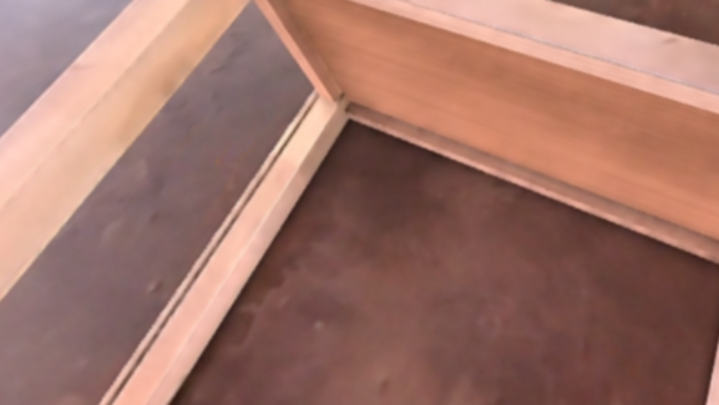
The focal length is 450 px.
[INFO] viewer distance to the spot at pixel [205, 0] (inches): 14.6
[INFO] the spot at pixel [101, 55] observed depth (inches): 14.2
[INFO] farthest of the spot at pixel [684, 241] and the spot at pixel [628, 77]: spot at pixel [684, 241]
[INFO] depth at the spot at pixel [47, 148] (inches): 13.5
[INFO] viewer distance to the spot at pixel [208, 21] (inches): 15.0
[INFO] the spot at pixel [129, 118] distance to camera (inches): 14.6
[INFO] 3D dist the spot at pixel [47, 148] to the spot at pixel [684, 241] (inches): 22.2
